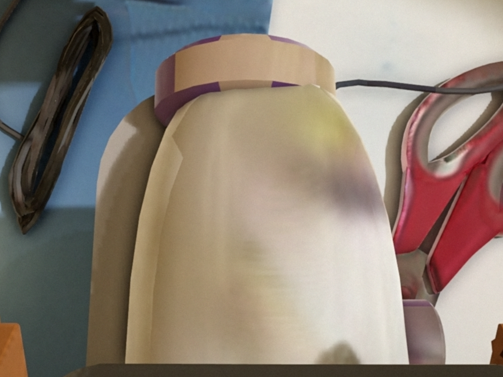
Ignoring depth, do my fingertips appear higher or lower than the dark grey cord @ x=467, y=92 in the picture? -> lower
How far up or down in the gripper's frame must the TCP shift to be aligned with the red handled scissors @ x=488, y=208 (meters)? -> 0.087 meters down
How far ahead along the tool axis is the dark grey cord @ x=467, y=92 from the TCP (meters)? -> 0.238 meters
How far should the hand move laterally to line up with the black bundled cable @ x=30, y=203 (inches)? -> 4.1 inches to the left
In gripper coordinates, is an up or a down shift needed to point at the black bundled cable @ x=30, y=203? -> down
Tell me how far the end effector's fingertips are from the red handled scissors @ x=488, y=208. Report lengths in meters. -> 0.250 meters
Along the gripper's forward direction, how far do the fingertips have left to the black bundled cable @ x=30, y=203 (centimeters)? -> 20.2 centimeters
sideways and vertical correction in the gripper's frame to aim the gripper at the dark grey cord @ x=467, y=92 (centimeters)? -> 11.6 centimeters to the right, then 4.0 centimeters down
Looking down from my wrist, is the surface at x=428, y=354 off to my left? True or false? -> false
